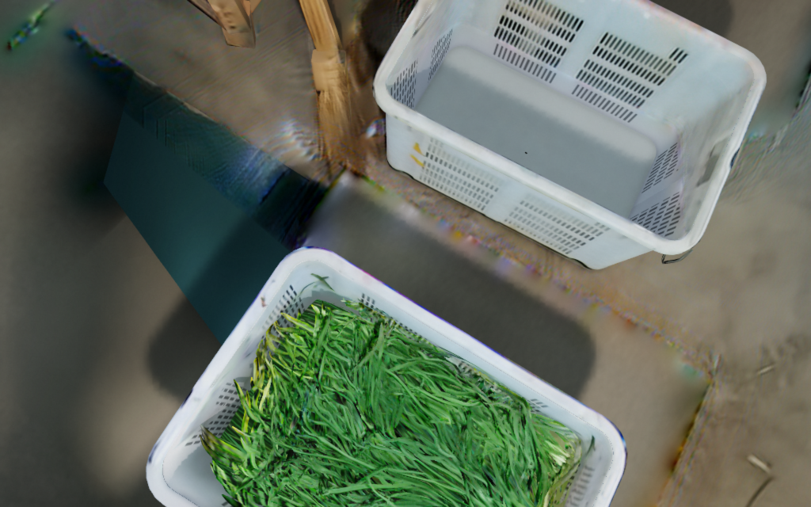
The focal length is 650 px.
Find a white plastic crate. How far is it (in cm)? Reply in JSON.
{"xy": [611, 142], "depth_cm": 162.8}
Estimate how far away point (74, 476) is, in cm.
134.6
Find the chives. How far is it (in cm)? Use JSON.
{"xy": [357, 379], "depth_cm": 119.0}
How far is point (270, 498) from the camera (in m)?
1.050
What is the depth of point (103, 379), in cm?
139.7
